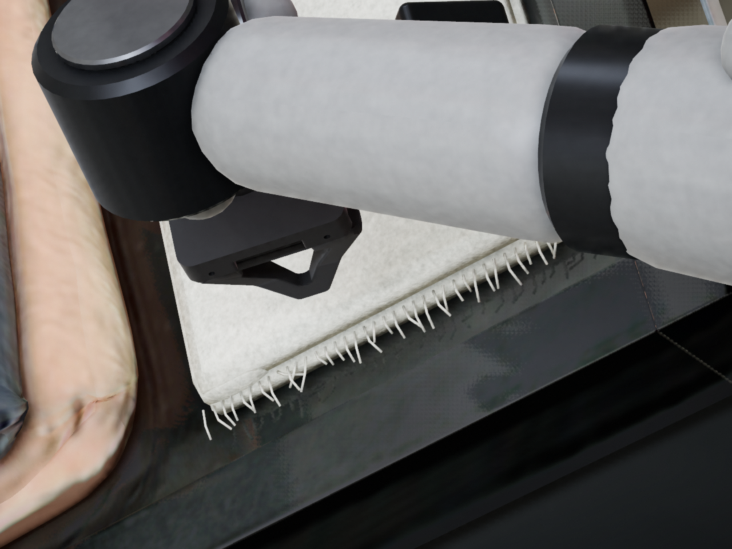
Tell me whether the surface at (206, 269) is closer to the camera than the surface at (519, 101). No.
Which of the surface at (492, 222) and the surface at (484, 428) is at the front, depth-wise? The surface at (492, 222).
Which of the surface at (455, 191) and the surface at (354, 279) is at the greater distance from the camera? The surface at (354, 279).
